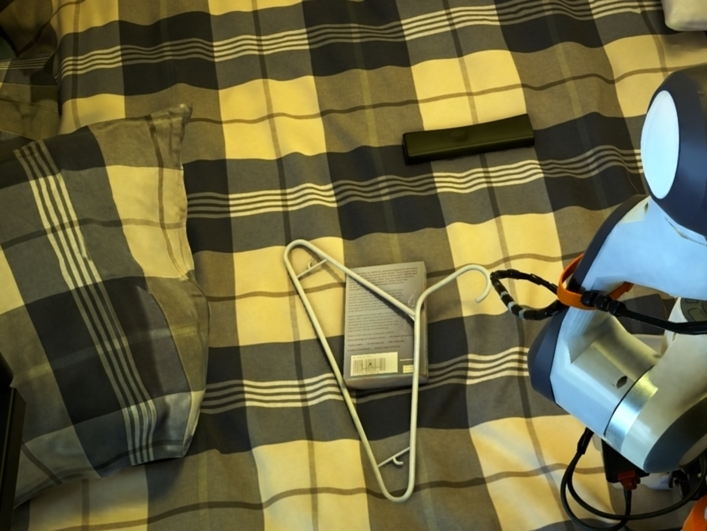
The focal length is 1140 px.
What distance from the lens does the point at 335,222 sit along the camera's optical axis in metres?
1.617

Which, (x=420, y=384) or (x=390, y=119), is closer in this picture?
(x=420, y=384)

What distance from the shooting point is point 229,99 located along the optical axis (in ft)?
5.754

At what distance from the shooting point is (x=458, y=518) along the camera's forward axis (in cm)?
132.2

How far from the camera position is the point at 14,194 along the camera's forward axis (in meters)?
1.349

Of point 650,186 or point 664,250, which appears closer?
point 650,186

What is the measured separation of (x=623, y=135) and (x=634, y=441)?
2.393 feet

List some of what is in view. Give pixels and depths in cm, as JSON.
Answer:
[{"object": "white clothes hanger", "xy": [410, 488], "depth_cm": 135.3}, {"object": "long black case", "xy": [503, 133], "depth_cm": 166.1}]

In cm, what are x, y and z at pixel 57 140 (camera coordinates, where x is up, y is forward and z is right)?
(15.7, 143.5, -37.3)

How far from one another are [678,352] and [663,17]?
0.895 metres

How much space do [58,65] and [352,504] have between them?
90.6 centimetres

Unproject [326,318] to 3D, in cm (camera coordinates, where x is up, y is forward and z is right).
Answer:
(-7.1, 153.2, -3.7)

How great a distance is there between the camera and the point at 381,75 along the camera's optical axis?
1.751 metres

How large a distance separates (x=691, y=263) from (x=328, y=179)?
857 mm

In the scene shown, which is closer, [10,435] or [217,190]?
[10,435]

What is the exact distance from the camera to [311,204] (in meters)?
1.628

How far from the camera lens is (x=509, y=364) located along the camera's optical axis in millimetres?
1434

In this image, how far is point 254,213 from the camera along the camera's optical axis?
1.633 meters
